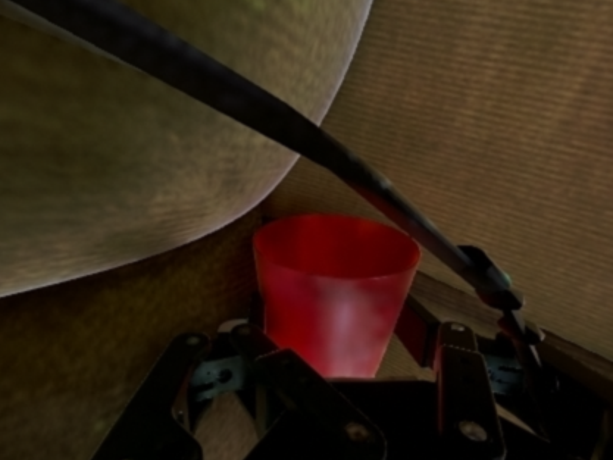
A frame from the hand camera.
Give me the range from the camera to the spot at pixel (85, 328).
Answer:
3.8 in
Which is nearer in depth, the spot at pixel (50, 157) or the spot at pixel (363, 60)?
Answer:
the spot at pixel (50, 157)
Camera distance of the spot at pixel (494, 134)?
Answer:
6.2 in
